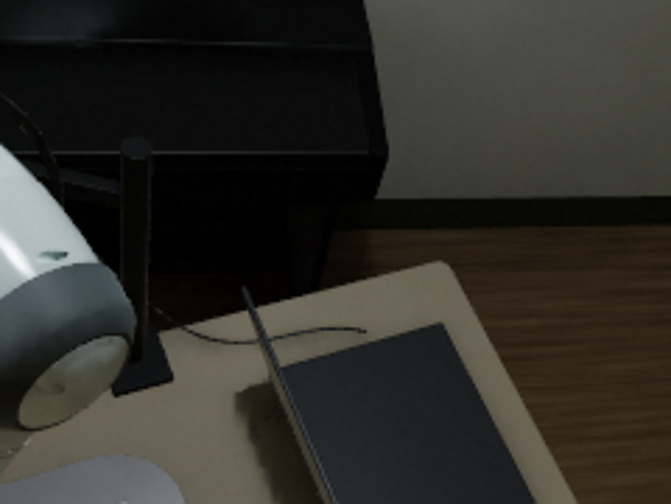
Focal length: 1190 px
please estimate depth for point (524, 443)
A: 0.37 m B: 0.57 m C: 0.90 m D: 1.41 m
D
What's the camera depth reading for point (406, 469)?
A: 1.35 m B: 0.86 m C: 3.30 m D: 2.11 m
A
Now find how far point (406, 469) is from point (401, 435).
A: 0.04 m B: 0.03 m
A
Find out if point (471, 1) is farther than 5 m from the camera
A: Yes B: No
B
Tell me how far into the scene point (401, 435) sits, measured from the camera.
A: 0.32 m B: 1.37 m C: 0.66 m D: 2.85 m
B
Check: point (93, 502) nearer than 2 m to camera?
A: Yes B: No
A
